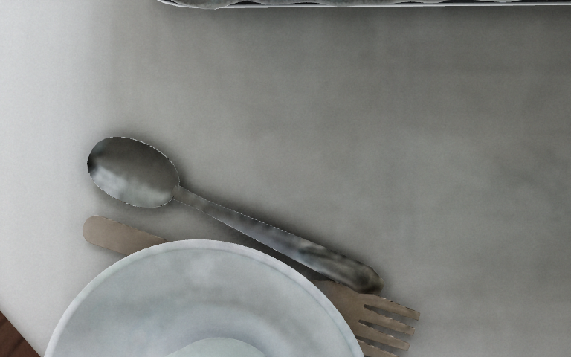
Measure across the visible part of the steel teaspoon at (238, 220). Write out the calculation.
Real size ≈ 14.6 cm
Edges: (90, 152), (382, 287)
Size in pixels = √((382 - 90)² + (287 - 152)²) = 322 px
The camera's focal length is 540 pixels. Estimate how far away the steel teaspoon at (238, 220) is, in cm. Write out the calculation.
Depth = focal length · real size / size in pixels = 540 · 14.6 / 322 = 24.5 cm
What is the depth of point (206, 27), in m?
0.25
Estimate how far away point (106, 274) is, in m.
0.21
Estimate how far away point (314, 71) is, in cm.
24.4
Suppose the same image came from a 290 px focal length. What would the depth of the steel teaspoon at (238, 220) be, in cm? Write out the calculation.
Depth = focal length · real size / size in pixels = 290 · 14.6 / 322 = 13.1 cm
